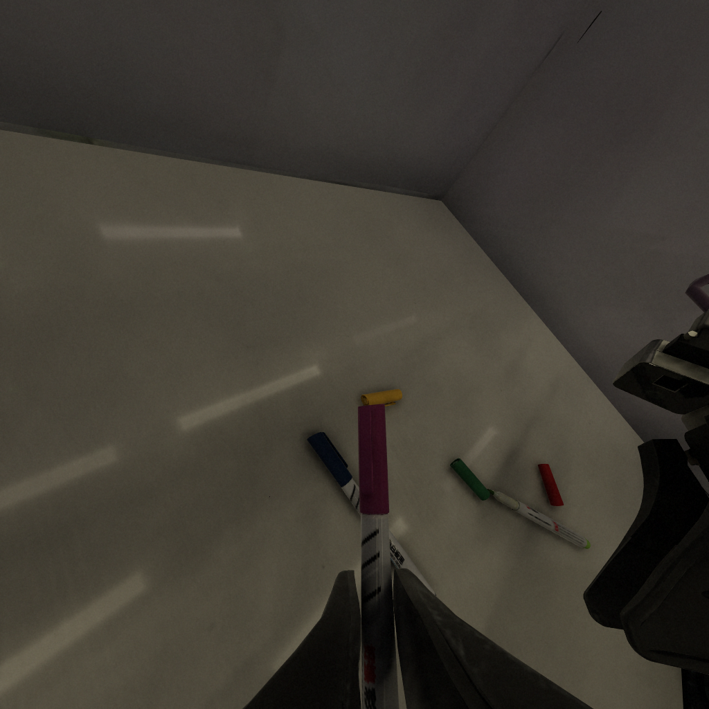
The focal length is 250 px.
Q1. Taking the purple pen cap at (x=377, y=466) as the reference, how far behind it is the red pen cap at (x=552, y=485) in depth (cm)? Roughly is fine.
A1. 18

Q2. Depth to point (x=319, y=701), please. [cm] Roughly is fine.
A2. 3

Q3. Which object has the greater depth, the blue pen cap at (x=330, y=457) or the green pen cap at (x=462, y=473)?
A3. green pen cap

